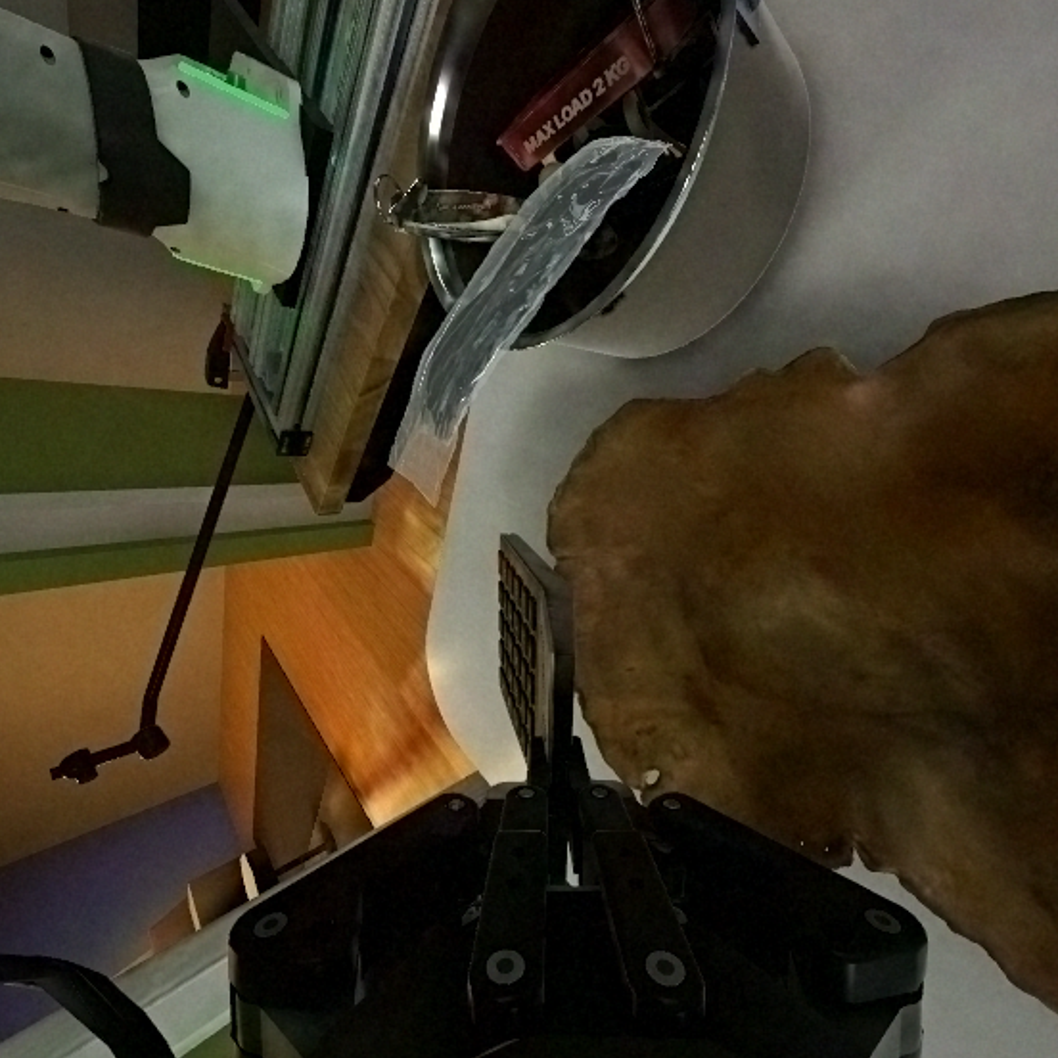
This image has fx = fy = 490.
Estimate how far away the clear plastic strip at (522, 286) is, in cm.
22.5
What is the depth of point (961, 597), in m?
0.198
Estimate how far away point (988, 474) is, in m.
0.173
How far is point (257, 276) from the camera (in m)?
0.489
